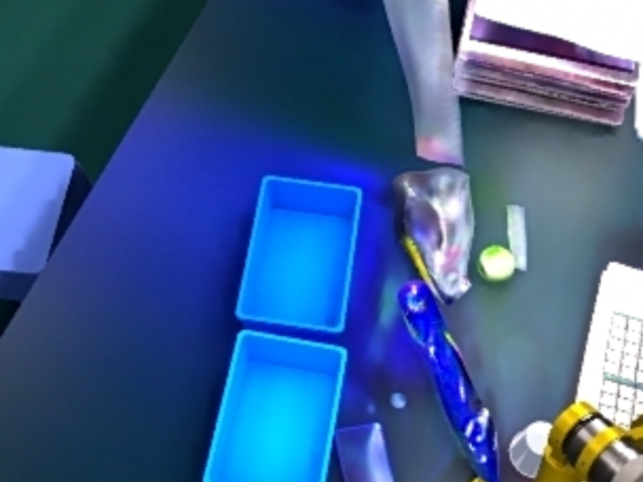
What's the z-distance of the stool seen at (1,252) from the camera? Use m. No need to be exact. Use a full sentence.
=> Seen from the camera, the stool seen at (1,252) lies at a depth of 2.1 meters.
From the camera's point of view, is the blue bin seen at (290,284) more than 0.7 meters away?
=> Yes
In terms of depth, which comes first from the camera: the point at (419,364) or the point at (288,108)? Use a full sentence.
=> In this photo, of the point at (419,364) and the point at (288,108), the one closer to the camera is the point at (419,364).
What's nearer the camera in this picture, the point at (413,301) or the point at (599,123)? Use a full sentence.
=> Of the point at (599,123) and the point at (413,301), the one nearer the lens is the point at (413,301).
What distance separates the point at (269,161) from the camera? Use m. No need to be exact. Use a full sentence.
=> The z-distance from the camera to the point at (269,161) is 1.8 meters.
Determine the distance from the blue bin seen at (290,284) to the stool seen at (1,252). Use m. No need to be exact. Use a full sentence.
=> The distance of the blue bin seen at (290,284) from the stool seen at (1,252) is about 0.7 meters.
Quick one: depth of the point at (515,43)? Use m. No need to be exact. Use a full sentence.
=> Relative to the camera, the point at (515,43) sits at a depth of 1.8 meters.
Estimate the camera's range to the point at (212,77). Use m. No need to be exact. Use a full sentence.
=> Seen from the camera, the point at (212,77) lies at a depth of 1.9 meters.
